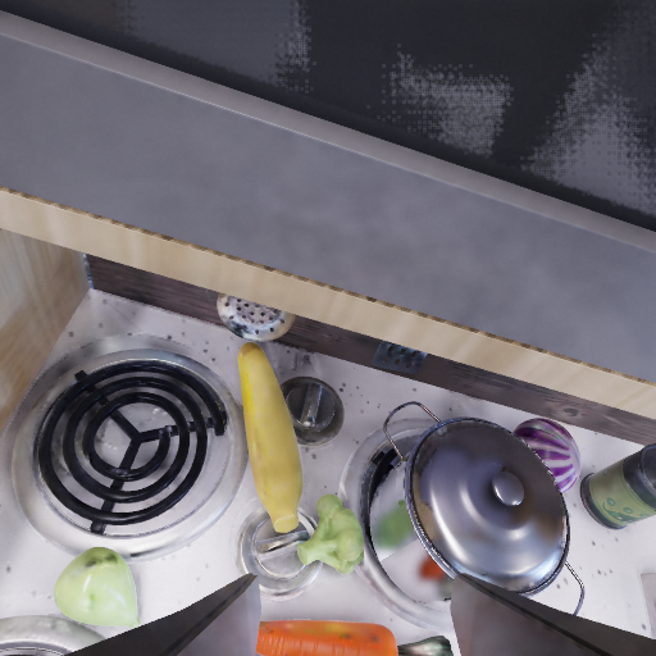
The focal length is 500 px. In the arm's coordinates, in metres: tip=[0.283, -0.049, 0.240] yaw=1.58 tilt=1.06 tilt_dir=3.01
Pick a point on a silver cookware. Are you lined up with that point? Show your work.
Silver cookware: at (479, 481)
Where the gripper would land if lowered vertically: (249, 645)
Offset right in the image ≈ 0.099 m
Offset up in the image ≈ 0.066 m
Image right, in the arm's axes = (cos(yaw), sin(yaw)) = (cos(1.58), sin(1.58)) = (-0.009, 1.000)
Image up, in the arm's axes = (-sin(yaw), cos(yaw)) = (-1.000, -0.009)
Move = offset right * image right + offset up * image up = 0.099 * (-0.009, 1.000) + 0.066 * (-1.000, -0.009) = (-0.067, 0.098) m
New position = tip + move = (0.283, -0.049) + (-0.067, 0.098) = (0.216, 0.049) m
Distance to move = sqrt((-0.067)^2 + 0.098^2) = 0.119 m
Lined up (within 0.02 m)? 0.119 >= 0.02, so no
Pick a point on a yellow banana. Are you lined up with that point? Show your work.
Yellow banana: at (263, 392)
Where the gripper would land if lowered vertically: (249, 645)
Offset right in the image ≈ -0.006 m, ignoring height (the point only appears right of the landing spot because of the viewpoint)
Offset up in the image ≈ 0.137 m
Image right, in the arm's axes = (cos(yaw), sin(yaw)) = (cos(1.58), sin(1.58)) = (-0.009, 1.000)
Image up, in the arm's axes = (-sin(yaw), cos(yaw)) = (-1.000, -0.009)
Move = offset right * image right + offset up * image up = -0.006 * (-0.009, 1.000) + 0.137 * (-1.000, -0.009) = (-0.137, -0.007) m
New position = tip + move = (0.283, -0.049) + (-0.137, -0.007) = (0.146, -0.056) m
Distance to move = sqrt((-0.137)^2 + (-0.007)^2) = 0.137 m
Lined up (within 0.02 m)? 0.137 >= 0.02, so no
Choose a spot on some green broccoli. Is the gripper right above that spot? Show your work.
Green broccoli: at (346, 552)
Where the gripper would land if lowered vertically: (249, 645)
Offset right in the image ≈ 0.047 m
Offset up in the image ≈ 0.043 m
Image right, in the arm's axes = (cos(yaw), sin(yaw)) = (cos(1.58), sin(1.58)) = (-0.009, 1.000)
Image up, in the arm's axes = (-sin(yaw), cos(yaw)) = (-1.000, -0.009)
Move = offset right * image right + offset up * image up = 0.047 * (-0.009, 1.000) + 0.043 * (-1.000, -0.009) = (-0.043, 0.047) m
New position = tip + move = (0.283, -0.049) + (-0.043, 0.047) = (0.240, -0.002) m
Distance to move = sqrt((-0.043)^2 + 0.047^2) = 0.064 m
Lined up (within 0.02 m)? 0.064 >= 0.02, so no
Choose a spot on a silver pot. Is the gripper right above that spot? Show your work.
Silver pot: at (409, 568)
Where the gripper would land if lowered vertically: (249, 645)
Offset right in the image ≈ 0.075 m
Offset up in the image ≈ 0.032 m
Image right, in the arm's axes = (cos(yaw), sin(yaw)) = (cos(1.58), sin(1.58)) = (-0.009, 1.000)
Image up, in the arm's axes = (-sin(yaw), cos(yaw)) = (-1.000, -0.009)
Move = offset right * image right + offset up * image up = 0.075 * (-0.009, 1.000) + 0.032 * (-1.000, -0.009) = (-0.033, 0.075) m
New position = tip + move = (0.283, -0.049) + (-0.033, 0.075) = (0.250, 0.026) m
Distance to move = sqrt((-0.033)^2 + 0.075^2) = 0.082 m
Lined up (within 0.02 m)? 0.082 >= 0.02, so no
